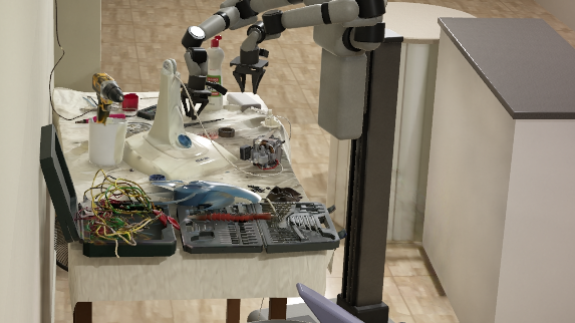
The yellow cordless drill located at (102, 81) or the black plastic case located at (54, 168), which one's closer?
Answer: The nearer one is the black plastic case.
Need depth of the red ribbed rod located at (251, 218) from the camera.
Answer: Close to 12.7 ft.
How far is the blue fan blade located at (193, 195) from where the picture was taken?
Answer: Close to 12.9 ft.
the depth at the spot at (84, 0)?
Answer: About 18.7 ft from the camera.
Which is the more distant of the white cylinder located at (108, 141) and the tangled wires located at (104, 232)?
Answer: The white cylinder, by depth.
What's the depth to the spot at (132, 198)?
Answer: Looks like 13.3 ft.
